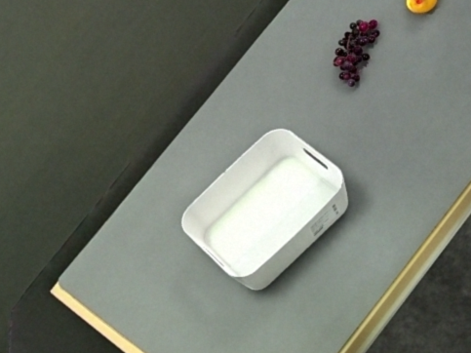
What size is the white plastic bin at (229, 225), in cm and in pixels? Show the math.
Real span ≈ 29.4 cm
Opposite edges: (214, 261), (321, 154)
Span in the image = √((321 - 214)² + (261 - 154)²) = 151 px
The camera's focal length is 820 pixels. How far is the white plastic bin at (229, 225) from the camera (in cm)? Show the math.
Depth = focal length · real span / span in the image = 820 · 29.4 / 151 = 159.7 cm
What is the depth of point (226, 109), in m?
1.832
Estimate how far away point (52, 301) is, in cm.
203.0
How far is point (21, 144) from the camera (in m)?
1.753
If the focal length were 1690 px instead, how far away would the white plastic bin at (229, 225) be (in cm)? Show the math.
Depth = focal length · real span / span in the image = 1690 · 29.4 / 151 = 329.0 cm
